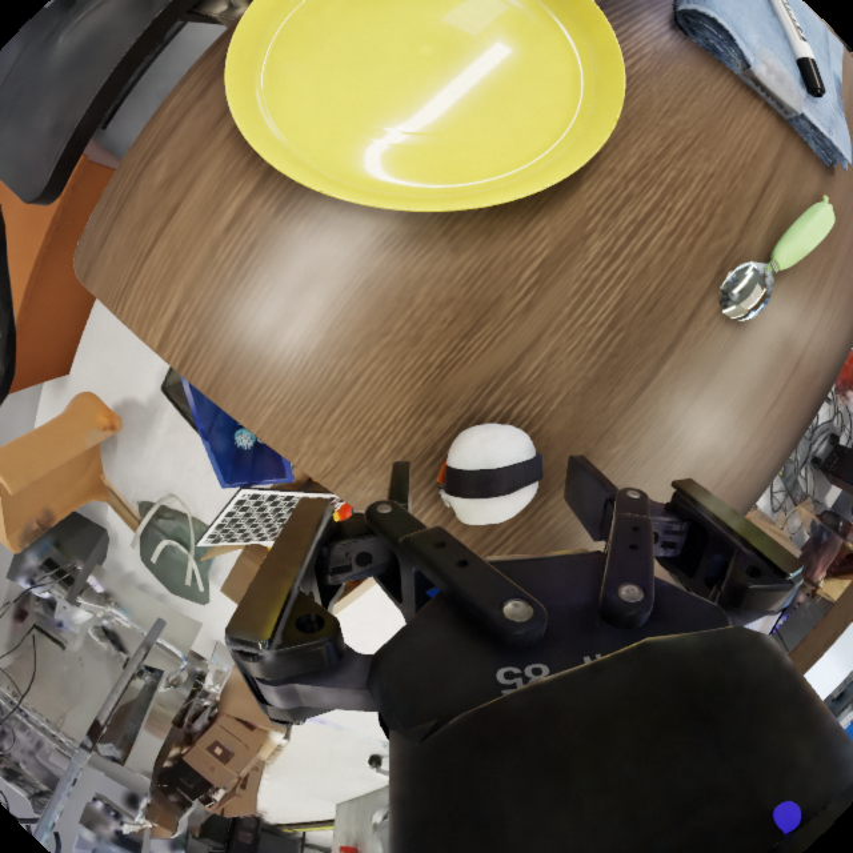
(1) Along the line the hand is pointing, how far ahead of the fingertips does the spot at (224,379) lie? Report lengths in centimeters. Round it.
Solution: About 2 cm, forward only.
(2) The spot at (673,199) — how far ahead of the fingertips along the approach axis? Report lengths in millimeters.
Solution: The spot at (673,199) is 20 mm ahead.
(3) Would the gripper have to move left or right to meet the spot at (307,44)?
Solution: left
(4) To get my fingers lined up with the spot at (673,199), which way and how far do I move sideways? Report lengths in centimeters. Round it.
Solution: 10 cm right to line up with the spot at (673,199).
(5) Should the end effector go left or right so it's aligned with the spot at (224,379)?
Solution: Left, as far as I can tell.
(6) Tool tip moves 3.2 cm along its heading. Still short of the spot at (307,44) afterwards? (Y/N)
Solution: N.
